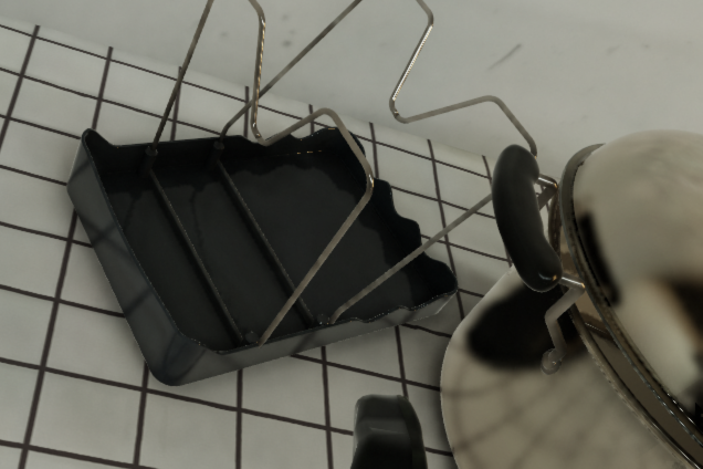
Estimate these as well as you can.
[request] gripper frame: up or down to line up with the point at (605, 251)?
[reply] To aim directly at the point at (605, 251), the end effector must shift, in its own frame, down.
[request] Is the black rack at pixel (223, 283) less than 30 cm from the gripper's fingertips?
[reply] No
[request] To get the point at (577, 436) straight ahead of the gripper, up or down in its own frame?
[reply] In the gripper's frame, the vertical direction toward the point at (577, 436) is down.
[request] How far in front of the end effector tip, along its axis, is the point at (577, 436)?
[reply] Looks like 22.8 cm.
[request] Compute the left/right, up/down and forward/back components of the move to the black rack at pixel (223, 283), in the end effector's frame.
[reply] Move the gripper 7.2 cm left, 12.2 cm down and 33.3 cm forward.
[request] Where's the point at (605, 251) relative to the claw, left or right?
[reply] Hmm, right.
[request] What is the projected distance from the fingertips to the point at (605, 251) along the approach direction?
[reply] About 23.3 cm along the axis.
